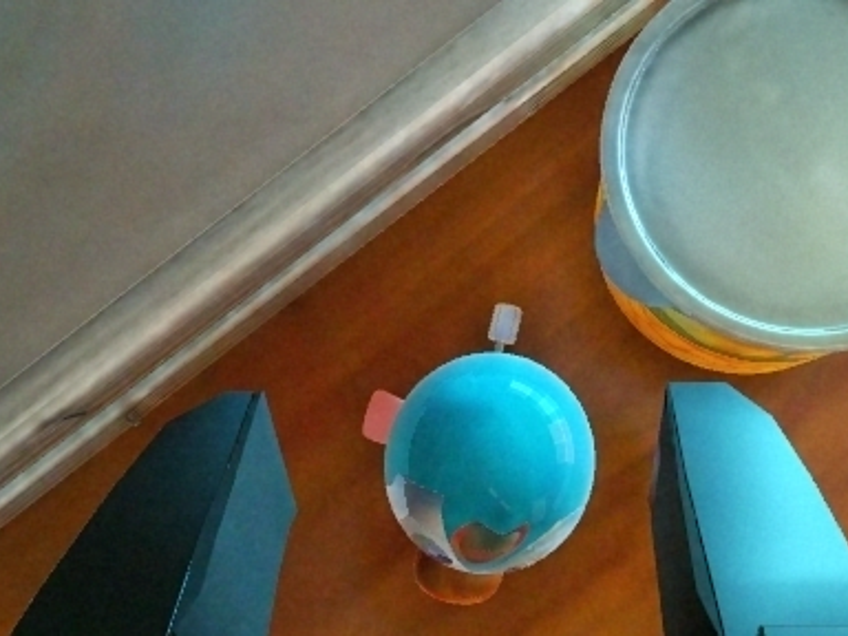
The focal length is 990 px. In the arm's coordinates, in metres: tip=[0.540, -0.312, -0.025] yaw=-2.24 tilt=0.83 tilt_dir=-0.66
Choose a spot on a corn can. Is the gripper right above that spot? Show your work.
Corn can: pixel (831, 184)
Going straight down, the gripper lands at: (473, 446)
Offset right in the picture ≈ 0.058 m
Offset up in the picture ≈ 0.043 m
Picture right, in the arm's axes = (cos(yaw), sin(yaw)) = (cos(-2.24), sin(-2.24)) = (-0.620, -0.784)
Picture up, in the arm's axes = (-sin(yaw), cos(yaw)) = (0.784, -0.620)
Move = offset right × picture right + offset up × picture up = 0.058 × (-0.620, -0.784) + 0.043 × (0.784, -0.620) = (-0.002, -0.072) m
Target = tip + move = (0.540, -0.312) + (-0.002, -0.072) = (0.538, -0.384) m
Distance to move = √((-0.002)² + (-0.072)²) = 0.072 m
Lined up (within 0.02 m)? 0.072 ≥ 0.02, so no
